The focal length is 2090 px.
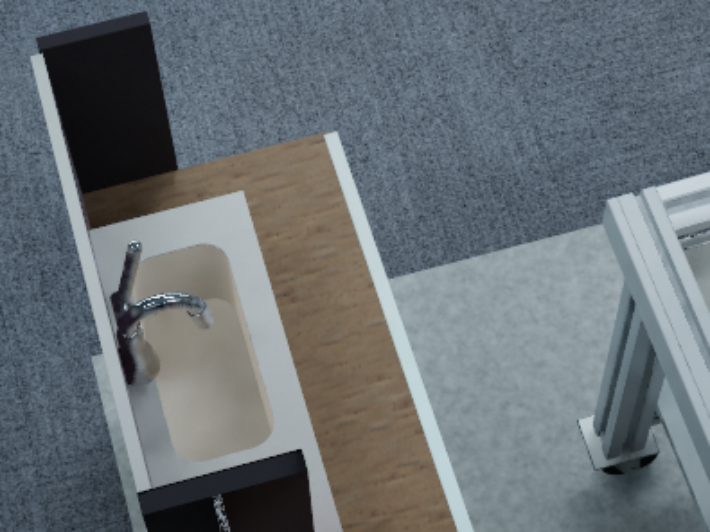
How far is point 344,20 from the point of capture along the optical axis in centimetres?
232.7

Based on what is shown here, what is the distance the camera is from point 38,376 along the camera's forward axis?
214.3 cm

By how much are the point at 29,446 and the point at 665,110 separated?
0.768 m

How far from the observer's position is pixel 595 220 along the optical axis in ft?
7.254

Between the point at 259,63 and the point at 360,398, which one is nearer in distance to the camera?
the point at 360,398

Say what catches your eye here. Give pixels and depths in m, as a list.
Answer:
- white cupboard (446, 480): 1.615 m

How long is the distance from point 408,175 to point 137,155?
0.585m

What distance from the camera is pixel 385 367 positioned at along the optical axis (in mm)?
1659

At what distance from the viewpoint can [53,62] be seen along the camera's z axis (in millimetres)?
1551

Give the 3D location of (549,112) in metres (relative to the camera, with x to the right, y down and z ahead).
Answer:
(0.211, -0.167, 2.270)

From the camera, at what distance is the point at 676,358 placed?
1.531 m

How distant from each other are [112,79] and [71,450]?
61.6 cm

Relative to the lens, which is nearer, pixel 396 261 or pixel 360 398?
pixel 360 398

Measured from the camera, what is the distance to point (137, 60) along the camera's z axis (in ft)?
5.182

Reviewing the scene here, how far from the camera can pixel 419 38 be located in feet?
7.596

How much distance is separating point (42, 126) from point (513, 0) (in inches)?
21.28

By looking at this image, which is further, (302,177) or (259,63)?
(259,63)

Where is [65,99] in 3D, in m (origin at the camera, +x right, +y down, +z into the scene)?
(-0.222, -0.127, 1.600)
